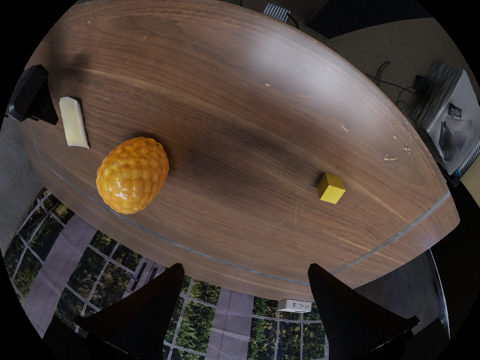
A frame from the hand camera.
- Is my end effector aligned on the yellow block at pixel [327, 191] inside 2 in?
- nope
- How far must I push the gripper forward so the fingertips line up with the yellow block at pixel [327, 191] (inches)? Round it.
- about 4 in
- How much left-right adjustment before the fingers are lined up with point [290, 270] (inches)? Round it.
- 4 in to the right
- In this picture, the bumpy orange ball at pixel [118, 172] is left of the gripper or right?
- left
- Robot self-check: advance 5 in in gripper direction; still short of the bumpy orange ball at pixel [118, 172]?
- nope
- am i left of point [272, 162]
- yep
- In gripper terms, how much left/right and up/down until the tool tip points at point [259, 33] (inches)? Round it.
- 0 in to the right / 7 in up
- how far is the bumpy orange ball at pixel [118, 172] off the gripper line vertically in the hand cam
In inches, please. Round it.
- 2 in up
